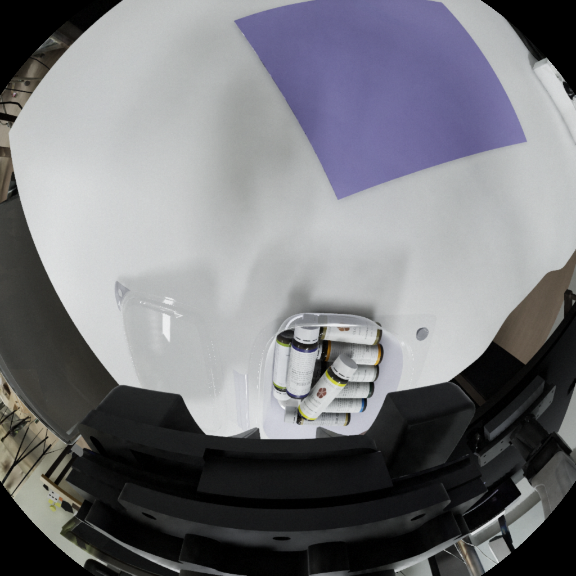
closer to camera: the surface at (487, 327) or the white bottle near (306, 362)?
white bottle near (306, 362)
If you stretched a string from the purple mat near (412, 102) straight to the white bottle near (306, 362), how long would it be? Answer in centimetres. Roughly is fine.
29
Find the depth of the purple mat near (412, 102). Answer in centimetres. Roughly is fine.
17
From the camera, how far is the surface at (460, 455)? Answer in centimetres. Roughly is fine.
29
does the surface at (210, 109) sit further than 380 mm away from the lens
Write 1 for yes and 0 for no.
0
